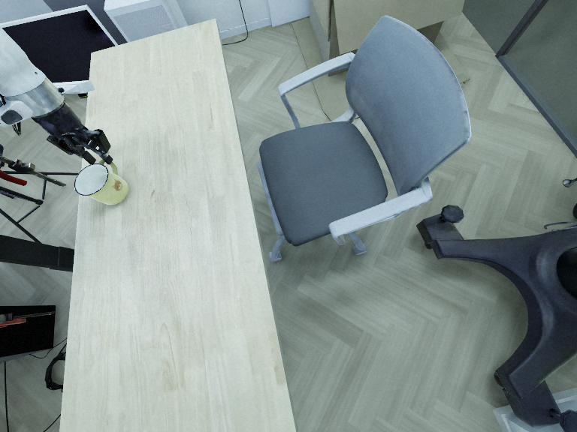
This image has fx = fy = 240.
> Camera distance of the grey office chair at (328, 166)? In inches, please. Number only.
37.2
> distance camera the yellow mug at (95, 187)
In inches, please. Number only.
27.8
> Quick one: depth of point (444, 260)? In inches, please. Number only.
47.7
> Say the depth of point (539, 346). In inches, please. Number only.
34.0
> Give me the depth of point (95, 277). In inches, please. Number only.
25.5
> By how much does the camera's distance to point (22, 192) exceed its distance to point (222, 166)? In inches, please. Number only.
36.9
